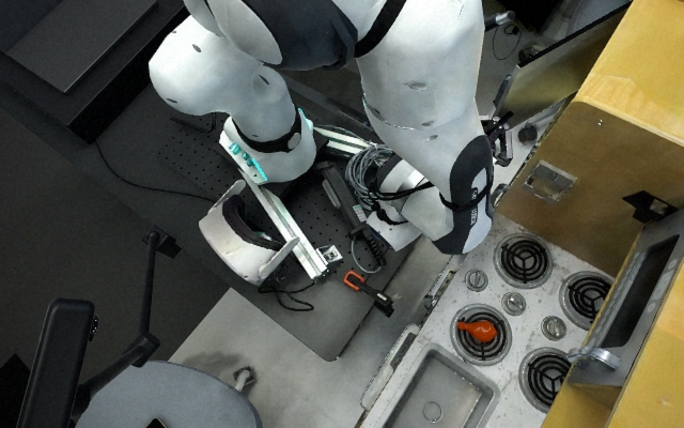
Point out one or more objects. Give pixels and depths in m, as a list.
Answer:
- enabling switch (358, 219): 0.853 m
- microwave door (643, 302): 0.601 m
- coiled grey cable (355, 156): 0.884 m
- orange toy drumstick (483, 327): 0.893 m
- headset (223, 216): 0.776 m

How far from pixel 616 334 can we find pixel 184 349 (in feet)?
4.549

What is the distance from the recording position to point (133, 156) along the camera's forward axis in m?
1.021

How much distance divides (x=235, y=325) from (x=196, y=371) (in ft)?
1.507

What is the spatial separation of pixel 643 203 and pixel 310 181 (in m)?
0.628

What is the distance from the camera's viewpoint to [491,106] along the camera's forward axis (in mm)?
1770

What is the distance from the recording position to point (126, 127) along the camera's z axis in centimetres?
105.4

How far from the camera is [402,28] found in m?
0.296

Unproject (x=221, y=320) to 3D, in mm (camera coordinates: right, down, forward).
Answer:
(-453, 401, 1553)

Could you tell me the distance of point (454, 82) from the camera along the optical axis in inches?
13.00

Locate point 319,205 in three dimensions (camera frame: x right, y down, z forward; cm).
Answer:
(-5.1, -1.8, 91.0)

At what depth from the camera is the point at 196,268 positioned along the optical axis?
5.367 feet

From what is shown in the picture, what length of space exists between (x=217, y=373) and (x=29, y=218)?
110.3 cm

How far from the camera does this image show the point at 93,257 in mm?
1693

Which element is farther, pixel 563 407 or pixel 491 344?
pixel 491 344

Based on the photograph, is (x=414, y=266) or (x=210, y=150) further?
(x=414, y=266)

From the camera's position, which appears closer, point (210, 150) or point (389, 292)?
point (210, 150)

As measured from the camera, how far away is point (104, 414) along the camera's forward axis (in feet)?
3.416
